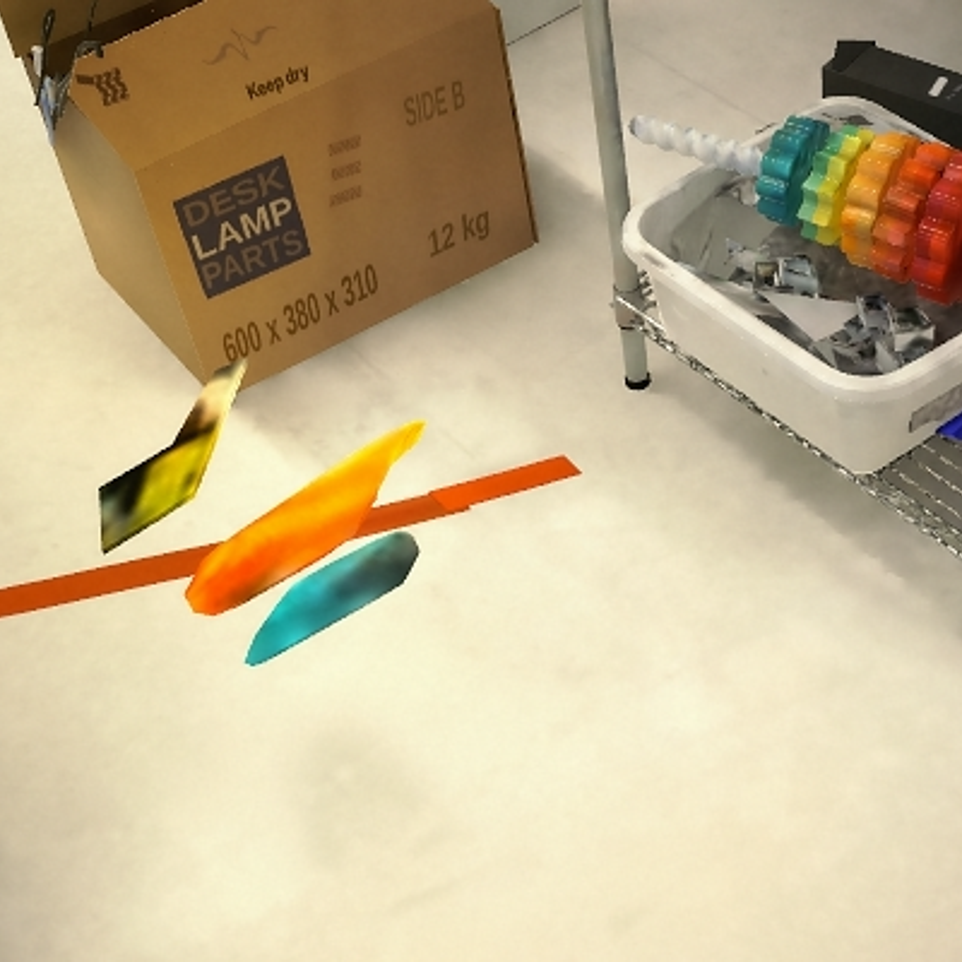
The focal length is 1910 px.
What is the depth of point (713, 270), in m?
1.93
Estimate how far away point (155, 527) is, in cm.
204.4
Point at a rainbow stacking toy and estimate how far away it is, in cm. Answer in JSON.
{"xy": [741, 162], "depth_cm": 179.3}
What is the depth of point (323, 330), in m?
2.19
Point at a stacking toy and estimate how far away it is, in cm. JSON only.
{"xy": [874, 174], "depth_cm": 168.9}
